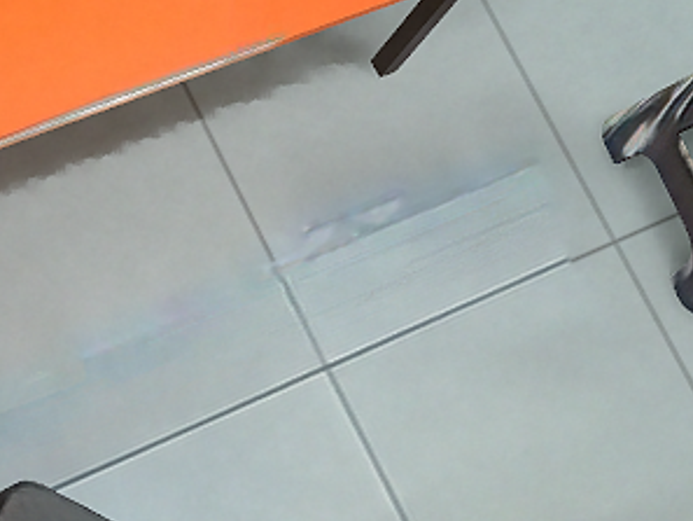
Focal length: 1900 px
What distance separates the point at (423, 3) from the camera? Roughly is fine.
Approximately 3.1m
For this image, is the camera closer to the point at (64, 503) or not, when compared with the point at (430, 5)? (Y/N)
Y
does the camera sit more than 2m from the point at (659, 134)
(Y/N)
Y
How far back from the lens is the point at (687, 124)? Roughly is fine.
Approximately 3.3m
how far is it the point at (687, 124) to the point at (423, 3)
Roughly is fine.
Approximately 0.5m
